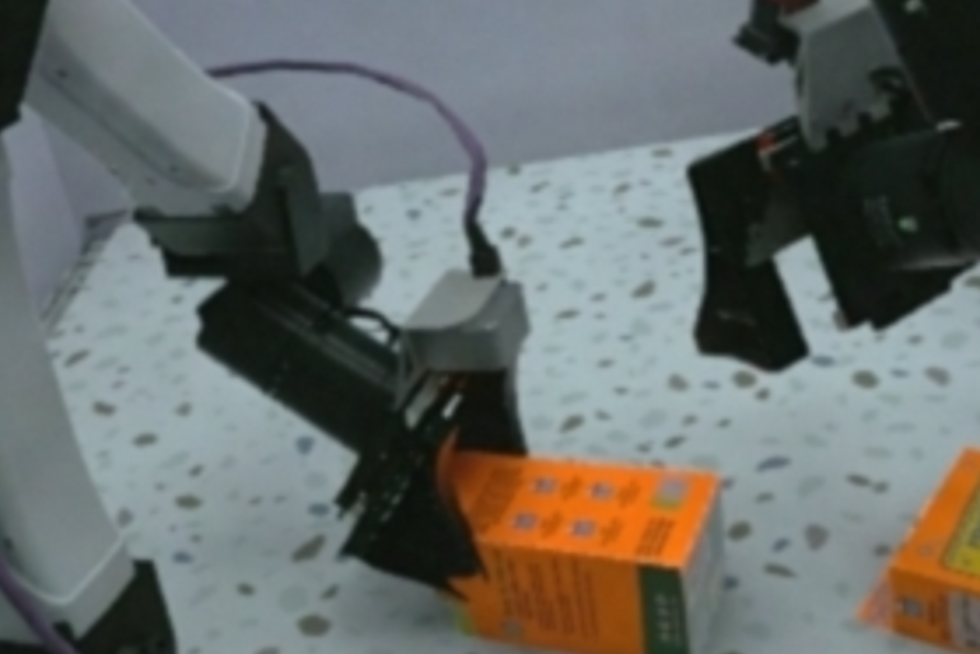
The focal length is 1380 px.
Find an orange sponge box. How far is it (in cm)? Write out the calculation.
Location: (659, 561)
Edge pixels: (476, 545), (724, 577)
Apparent size = √((724 − 476)² + (577 − 545)²) = 250 px
Real size ≈ 12.5 cm
Distance = focal length × real size / apparent size = 1380 × 12.5 / 250 = 69.0 cm
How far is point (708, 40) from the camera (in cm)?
119.3
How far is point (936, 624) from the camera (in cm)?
63.7
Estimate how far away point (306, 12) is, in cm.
123.0
